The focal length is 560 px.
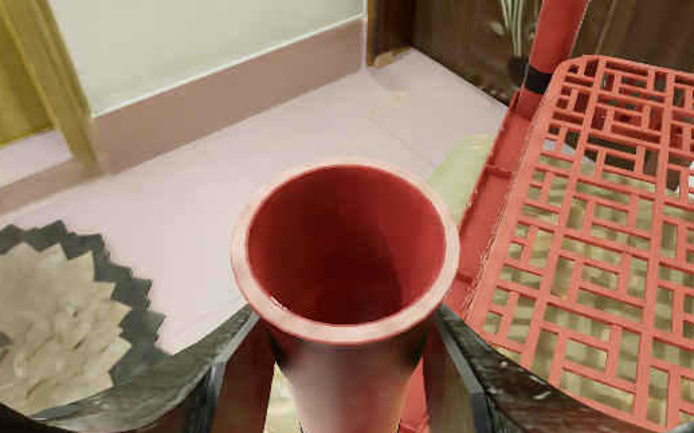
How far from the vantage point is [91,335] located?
3.272 ft

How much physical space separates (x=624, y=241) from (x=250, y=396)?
0.408 meters

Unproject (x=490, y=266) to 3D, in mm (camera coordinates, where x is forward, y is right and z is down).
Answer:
(327, 84, 29)

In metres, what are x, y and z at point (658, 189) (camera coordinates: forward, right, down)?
(0.370, 0.206, -0.018)

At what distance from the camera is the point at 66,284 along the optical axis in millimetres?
1076

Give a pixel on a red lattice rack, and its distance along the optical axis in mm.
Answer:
[505, 184], 490 mm

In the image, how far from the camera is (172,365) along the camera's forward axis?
0.095 metres

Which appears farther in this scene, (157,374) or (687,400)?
(687,400)

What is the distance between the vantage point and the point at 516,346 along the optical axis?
290 mm

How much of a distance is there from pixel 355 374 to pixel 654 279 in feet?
0.868

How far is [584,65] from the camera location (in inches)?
18.89

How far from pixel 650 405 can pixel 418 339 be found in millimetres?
303

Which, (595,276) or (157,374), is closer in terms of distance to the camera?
(157,374)

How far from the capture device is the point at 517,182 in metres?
0.379

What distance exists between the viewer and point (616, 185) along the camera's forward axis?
1.223 feet

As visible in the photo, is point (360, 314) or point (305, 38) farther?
point (305, 38)

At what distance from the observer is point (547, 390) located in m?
0.086

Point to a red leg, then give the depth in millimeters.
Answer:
(316,256), 149 millimeters

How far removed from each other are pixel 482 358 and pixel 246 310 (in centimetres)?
5.5
